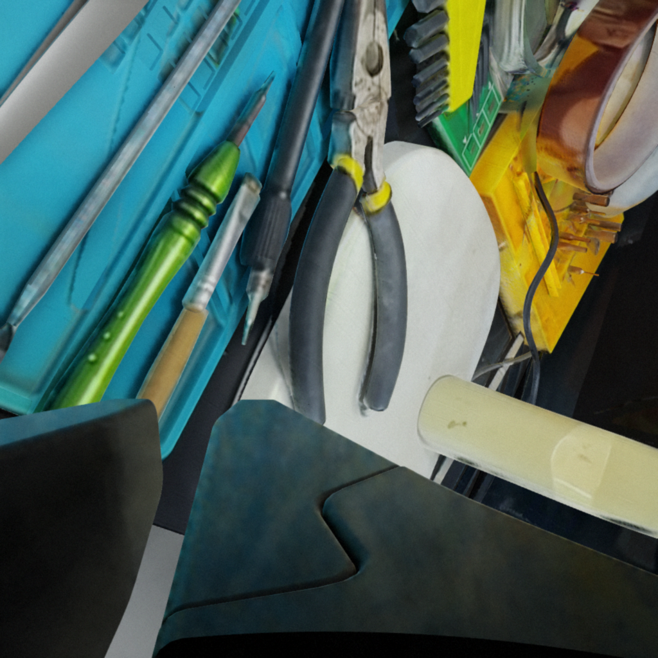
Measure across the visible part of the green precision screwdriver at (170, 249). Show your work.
Physical span ≈ 1.0 cm
Edges: (151, 237), (186, 259)
Apparent span = √((186 - 151)² + (259 - 237)²) = 41 px
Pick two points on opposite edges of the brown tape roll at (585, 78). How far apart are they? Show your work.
Physical span ≈ 7.8 cm
Edges: (596, 3), (596, 195)
Apparent span = 195 - 3 = 192 px
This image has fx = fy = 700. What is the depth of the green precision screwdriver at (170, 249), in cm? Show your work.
Distance = focal length × physical span / apparent span = 700 × 1.0 / 41 = 17.1 cm
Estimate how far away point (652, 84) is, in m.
0.314
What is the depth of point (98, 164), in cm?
16.1
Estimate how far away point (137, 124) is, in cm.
16.2
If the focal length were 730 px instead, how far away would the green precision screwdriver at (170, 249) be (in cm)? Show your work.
Distance = focal length × physical span / apparent span = 730 × 1.0 / 41 = 17.8 cm
